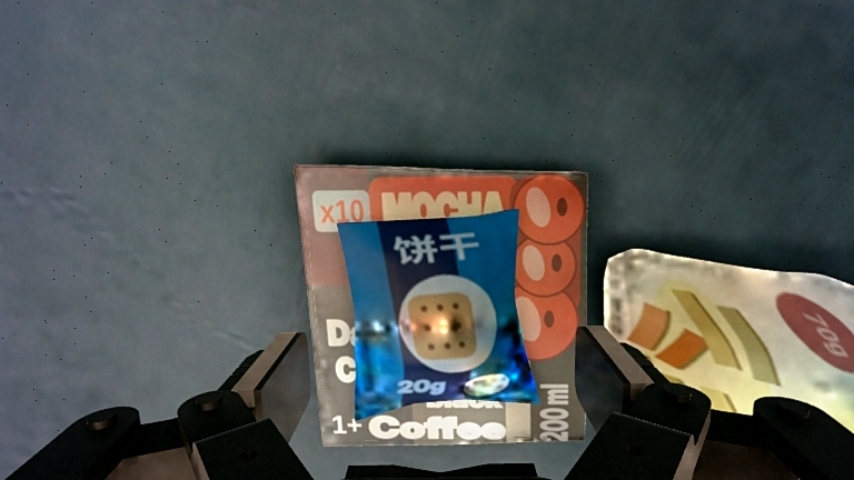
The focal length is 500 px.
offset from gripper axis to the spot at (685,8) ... right: 10 cm and up: 11 cm
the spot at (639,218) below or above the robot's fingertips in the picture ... above
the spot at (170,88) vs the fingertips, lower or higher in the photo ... higher
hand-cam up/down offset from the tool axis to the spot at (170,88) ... up: 8 cm
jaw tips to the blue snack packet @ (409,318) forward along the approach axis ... 4 cm
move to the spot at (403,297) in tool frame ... left: 1 cm, up: 0 cm and forward: 4 cm
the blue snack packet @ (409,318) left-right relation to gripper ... left
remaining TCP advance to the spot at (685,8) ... 8 cm
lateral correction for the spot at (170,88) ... left
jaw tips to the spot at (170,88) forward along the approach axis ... 8 cm
